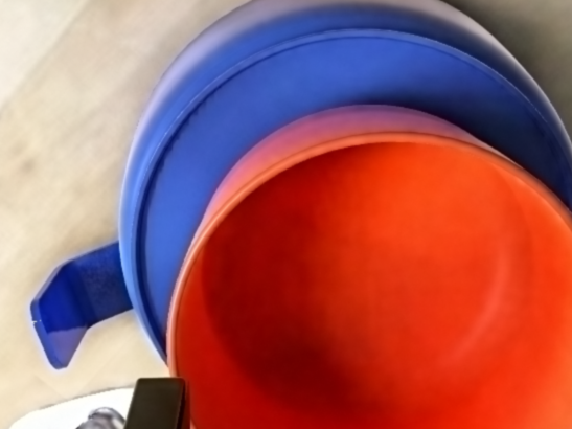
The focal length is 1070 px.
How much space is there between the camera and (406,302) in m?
0.224

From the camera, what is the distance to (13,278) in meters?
0.275

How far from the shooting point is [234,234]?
21.9 centimetres

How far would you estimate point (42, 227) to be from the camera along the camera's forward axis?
0.271 metres

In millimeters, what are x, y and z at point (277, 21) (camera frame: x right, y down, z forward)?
(-2, -40, 221)

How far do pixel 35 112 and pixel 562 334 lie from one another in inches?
5.45

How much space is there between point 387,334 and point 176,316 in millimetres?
64

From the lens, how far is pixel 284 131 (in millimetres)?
202

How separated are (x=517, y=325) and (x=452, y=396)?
2.0cm

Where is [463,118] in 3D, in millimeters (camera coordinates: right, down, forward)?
(36, -19, 220)

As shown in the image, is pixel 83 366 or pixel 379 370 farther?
pixel 83 366

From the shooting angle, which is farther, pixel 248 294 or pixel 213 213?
pixel 248 294

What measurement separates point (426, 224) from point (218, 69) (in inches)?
2.09

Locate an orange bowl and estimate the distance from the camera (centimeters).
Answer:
(350, 337), 22.6 centimeters

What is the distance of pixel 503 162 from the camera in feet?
0.560

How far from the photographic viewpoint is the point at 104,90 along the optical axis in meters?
0.262

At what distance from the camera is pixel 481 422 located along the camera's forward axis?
210 millimetres

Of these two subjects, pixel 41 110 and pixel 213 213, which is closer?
pixel 213 213
